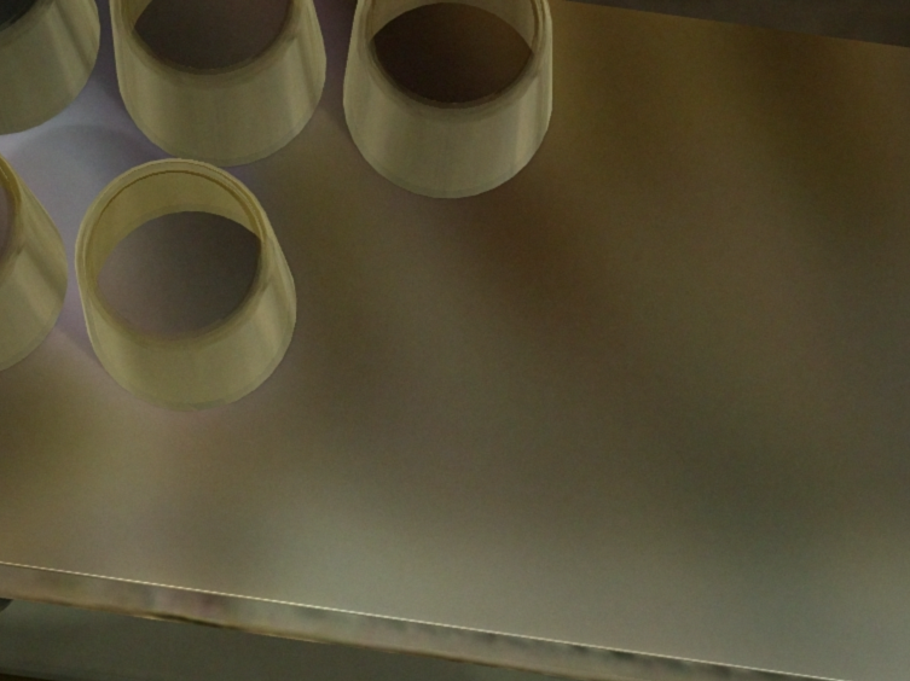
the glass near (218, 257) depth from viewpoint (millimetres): 980
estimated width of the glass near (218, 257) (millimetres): 63
